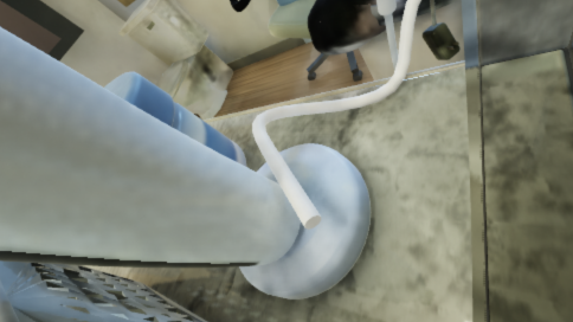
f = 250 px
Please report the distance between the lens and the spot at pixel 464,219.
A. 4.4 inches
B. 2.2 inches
B. 2.2 inches
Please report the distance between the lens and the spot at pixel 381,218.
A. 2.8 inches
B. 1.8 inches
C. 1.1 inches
A. 2.8 inches
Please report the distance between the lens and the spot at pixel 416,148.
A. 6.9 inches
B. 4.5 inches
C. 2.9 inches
C. 2.9 inches
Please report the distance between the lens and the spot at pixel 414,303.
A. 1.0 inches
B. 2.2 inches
B. 2.2 inches
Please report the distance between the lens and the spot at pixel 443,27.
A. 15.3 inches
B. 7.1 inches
A. 15.3 inches
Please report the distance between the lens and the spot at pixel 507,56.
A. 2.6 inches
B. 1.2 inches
A. 2.6 inches
